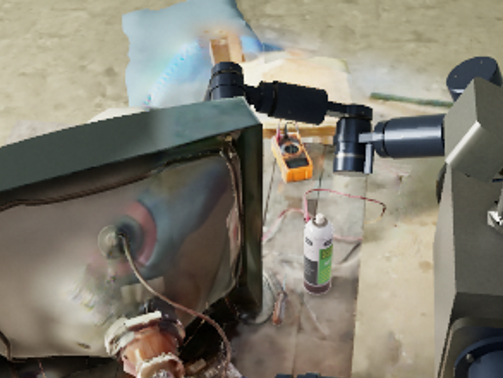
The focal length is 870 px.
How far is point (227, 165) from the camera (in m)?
1.364
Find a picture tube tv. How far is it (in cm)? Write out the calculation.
Position in the image: (24, 317)
Edge pixels: (75, 125), (124, 371)
Size in pixels = √((124 − 75)² + (371 − 125)²) = 251 px
Actual size ≈ 37.8 cm
Depth = focal length × actual size ÷ size in pixels = 870 × 37.8 ÷ 251 = 131.0 cm
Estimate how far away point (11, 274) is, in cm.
127.0
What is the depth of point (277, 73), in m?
2.806
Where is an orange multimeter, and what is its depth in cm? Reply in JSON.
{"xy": [292, 162], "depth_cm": 196.2}
